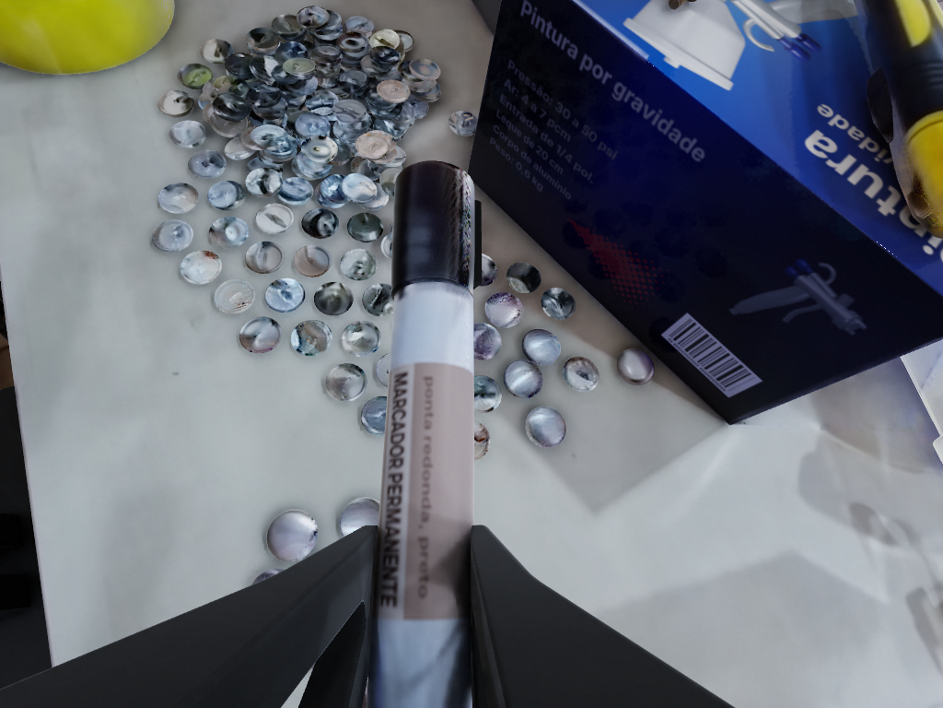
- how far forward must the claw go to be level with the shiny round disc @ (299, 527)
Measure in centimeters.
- 11 centimeters
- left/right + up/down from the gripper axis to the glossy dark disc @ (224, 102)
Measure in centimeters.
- left: 14 centimeters / up: 13 centimeters
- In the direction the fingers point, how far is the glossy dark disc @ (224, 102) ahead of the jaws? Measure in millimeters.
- 235 millimeters
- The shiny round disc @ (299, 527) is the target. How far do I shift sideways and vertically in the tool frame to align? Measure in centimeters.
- left: 7 centimeters / down: 7 centimeters
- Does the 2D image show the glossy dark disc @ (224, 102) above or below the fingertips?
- above
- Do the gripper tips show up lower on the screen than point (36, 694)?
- no
